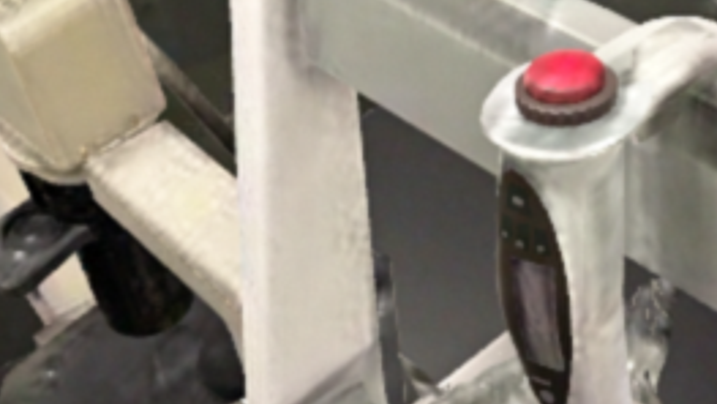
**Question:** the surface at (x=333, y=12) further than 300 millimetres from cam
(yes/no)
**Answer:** yes

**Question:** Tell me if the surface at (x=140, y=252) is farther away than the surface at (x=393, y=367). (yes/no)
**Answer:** no

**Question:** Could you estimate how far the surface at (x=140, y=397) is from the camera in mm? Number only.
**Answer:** 764

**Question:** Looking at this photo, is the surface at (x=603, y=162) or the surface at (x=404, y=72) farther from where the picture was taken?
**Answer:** surface at (x=404, y=72)

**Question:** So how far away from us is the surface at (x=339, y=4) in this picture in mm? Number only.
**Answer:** 428

